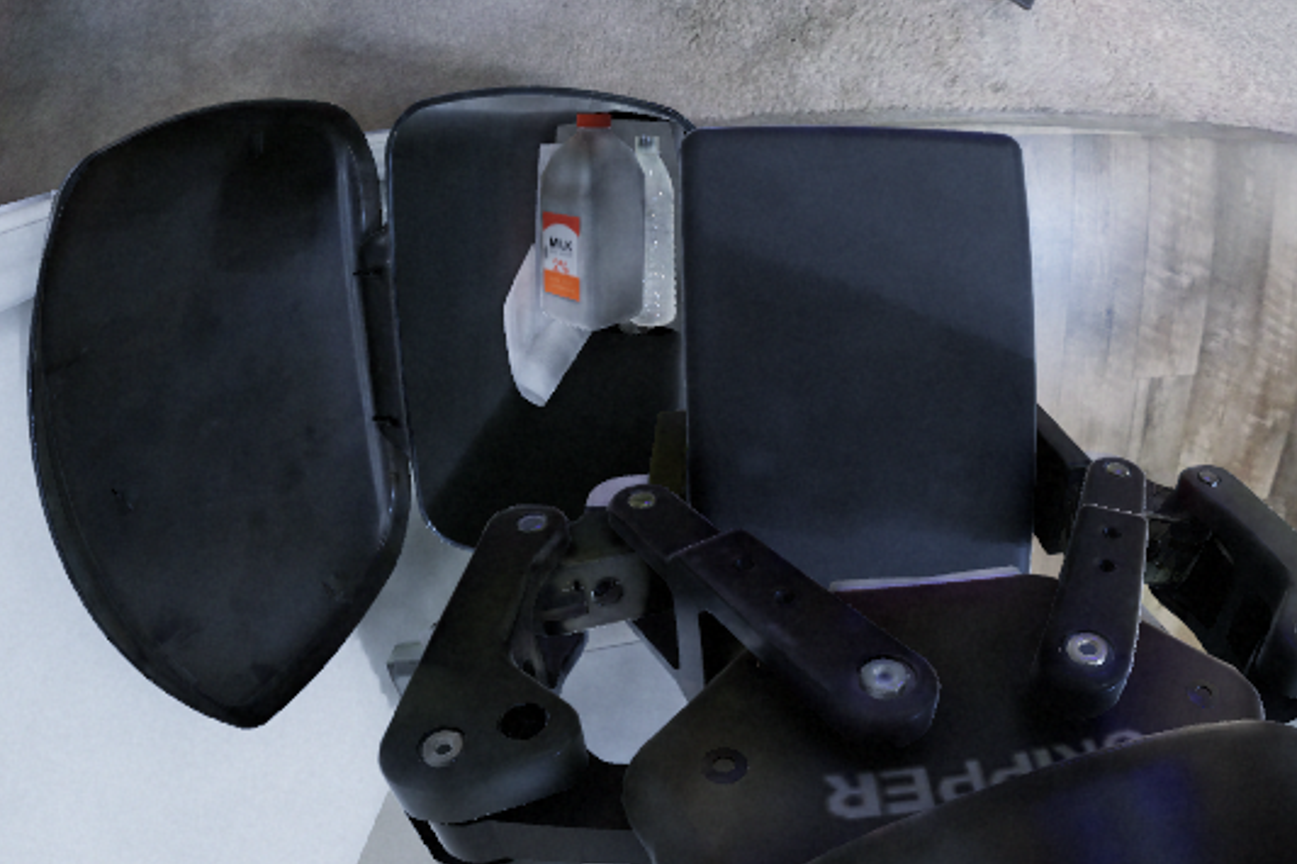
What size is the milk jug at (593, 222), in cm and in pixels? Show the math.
Real size ≈ 23.1 cm
Endpoints: (593, 128), (593, 330)
Size in pixels = 330 - 128 = 202 px
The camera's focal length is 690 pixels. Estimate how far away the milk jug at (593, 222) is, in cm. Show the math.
Distance from the camera = focal length × real size / size in pixels = 690 × 23.1 / 202 = 78.9 cm
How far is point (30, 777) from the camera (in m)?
0.23
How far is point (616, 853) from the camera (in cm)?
6.9
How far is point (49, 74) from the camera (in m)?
0.89
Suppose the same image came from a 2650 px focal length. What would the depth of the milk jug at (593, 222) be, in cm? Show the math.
Distance from the camera = focal length × real size / size in pixels = 2650 × 23.1 / 202 = 303.0 cm
